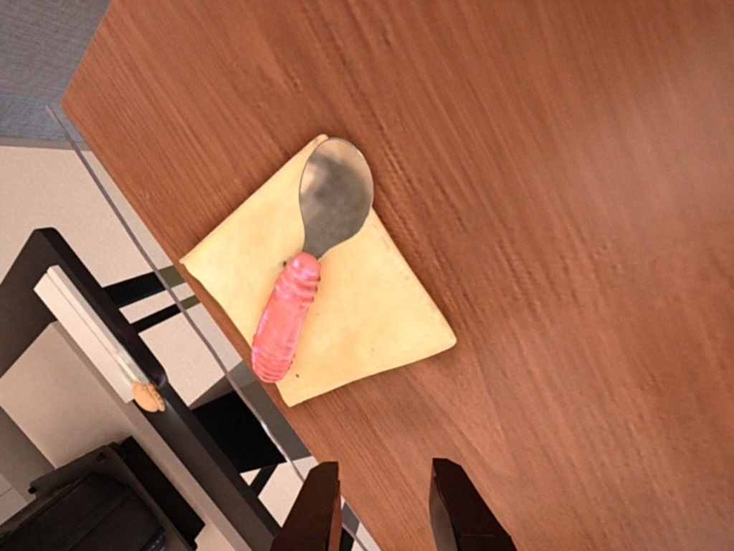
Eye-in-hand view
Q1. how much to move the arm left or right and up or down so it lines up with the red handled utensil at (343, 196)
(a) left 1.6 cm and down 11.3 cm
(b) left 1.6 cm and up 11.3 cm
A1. b

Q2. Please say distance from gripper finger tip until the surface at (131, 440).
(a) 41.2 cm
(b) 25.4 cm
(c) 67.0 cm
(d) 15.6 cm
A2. b

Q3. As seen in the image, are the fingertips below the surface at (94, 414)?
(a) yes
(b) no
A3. a

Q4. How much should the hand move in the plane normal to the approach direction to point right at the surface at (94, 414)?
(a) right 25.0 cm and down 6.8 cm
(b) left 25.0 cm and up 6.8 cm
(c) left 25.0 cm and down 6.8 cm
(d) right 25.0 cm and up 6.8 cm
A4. c

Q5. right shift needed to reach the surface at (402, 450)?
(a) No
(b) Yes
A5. b

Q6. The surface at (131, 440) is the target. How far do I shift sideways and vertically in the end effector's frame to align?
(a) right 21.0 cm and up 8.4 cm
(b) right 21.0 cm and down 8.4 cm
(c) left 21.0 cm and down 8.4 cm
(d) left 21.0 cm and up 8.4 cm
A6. c

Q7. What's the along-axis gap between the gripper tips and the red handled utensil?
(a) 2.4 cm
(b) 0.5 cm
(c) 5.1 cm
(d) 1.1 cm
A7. a

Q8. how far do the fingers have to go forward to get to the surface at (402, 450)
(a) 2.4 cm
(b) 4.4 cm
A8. b

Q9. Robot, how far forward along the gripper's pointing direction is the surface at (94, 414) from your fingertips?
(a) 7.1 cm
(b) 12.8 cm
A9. b

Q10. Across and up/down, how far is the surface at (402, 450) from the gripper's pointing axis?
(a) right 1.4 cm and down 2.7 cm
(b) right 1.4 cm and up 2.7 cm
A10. a

